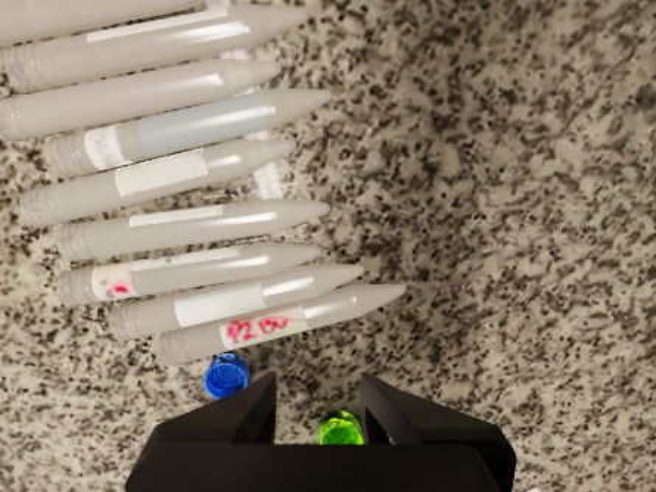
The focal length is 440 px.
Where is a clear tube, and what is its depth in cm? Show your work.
Pixel: (87, 150)
Opposite edges: (47, 161), (331, 97)
Size in pixels = √((331 − 47)² + (161 − 97)²) = 291 px
Physical size ≈ 11.8 cm
Depth = focal length × physical size ÷ size in pixels = 440 × 11.8 ÷ 291 = 17.8 cm
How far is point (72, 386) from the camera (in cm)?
23.0
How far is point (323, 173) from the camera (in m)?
0.199
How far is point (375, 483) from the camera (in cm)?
8.3
